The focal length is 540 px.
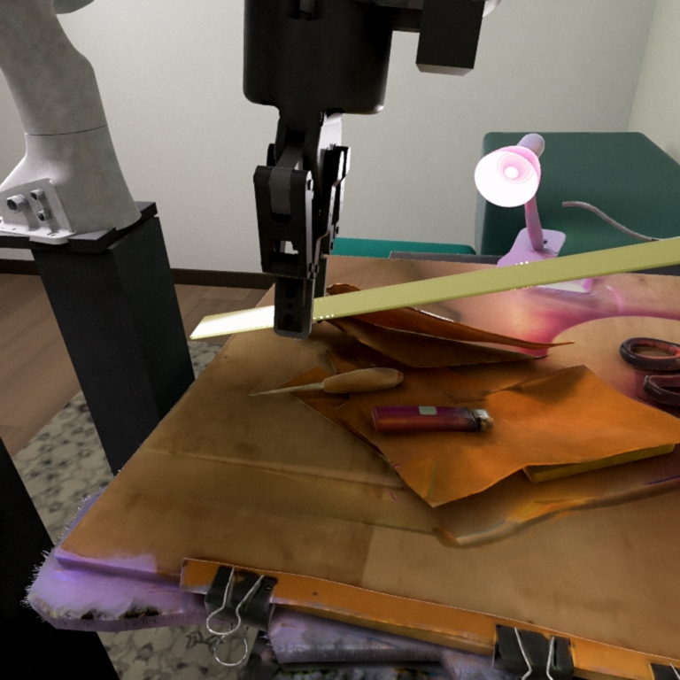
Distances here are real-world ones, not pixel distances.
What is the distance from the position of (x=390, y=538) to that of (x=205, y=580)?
105 millimetres

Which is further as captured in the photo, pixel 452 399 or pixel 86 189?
pixel 86 189

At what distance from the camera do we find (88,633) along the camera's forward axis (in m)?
0.802

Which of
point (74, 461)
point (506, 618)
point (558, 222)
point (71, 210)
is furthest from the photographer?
point (74, 461)

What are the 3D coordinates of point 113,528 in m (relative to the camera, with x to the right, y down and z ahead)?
(-0.137, 0.114, 0.330)

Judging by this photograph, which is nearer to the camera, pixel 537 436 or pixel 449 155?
pixel 537 436

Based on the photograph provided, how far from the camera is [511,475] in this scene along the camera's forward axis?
35.2 cm

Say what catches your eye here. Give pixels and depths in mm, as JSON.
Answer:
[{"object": "black binder clip", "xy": [537, 649], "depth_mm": 255}, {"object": "wooden handled awl", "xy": [359, 385], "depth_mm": 422}, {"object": "yellow green ruler", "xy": [436, 291], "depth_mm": 316}, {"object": "purple lighter", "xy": [445, 419], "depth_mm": 364}]

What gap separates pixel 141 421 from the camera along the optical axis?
970 millimetres

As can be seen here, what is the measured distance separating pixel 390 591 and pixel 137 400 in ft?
2.485

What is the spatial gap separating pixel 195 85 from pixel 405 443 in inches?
79.46

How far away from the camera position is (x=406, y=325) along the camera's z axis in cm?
48.5

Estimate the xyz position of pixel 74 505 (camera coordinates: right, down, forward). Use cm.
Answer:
(-67.5, 42.1, 138.3)

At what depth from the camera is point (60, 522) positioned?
1337 mm

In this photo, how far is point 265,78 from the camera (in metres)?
0.258

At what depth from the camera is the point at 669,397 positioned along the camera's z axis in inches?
15.72

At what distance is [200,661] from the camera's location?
1.038 meters

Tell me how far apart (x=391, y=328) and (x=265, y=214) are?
10.90 inches
